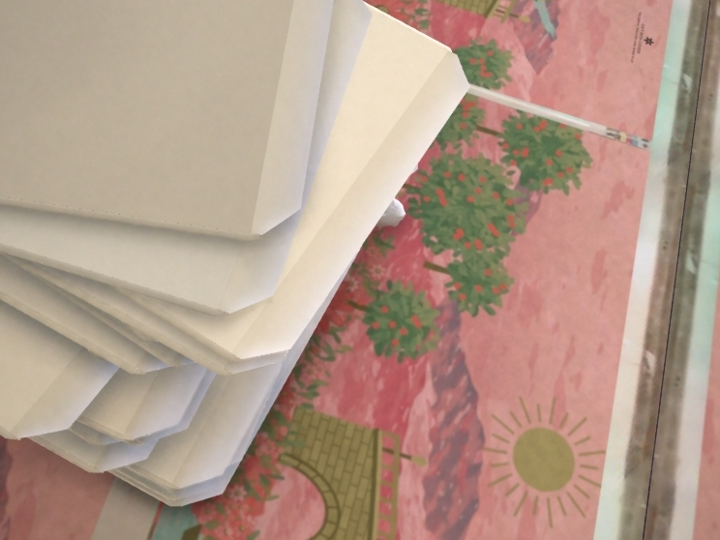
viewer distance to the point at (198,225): 34.5 centimetres.
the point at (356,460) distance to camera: 43.9 centimetres.
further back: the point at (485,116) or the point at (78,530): The point at (485,116).
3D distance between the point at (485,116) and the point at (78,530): 33.0 centimetres.
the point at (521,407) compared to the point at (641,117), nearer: The point at (521,407).
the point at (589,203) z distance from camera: 52.2 centimetres.
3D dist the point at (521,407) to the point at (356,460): 9.4 centimetres.
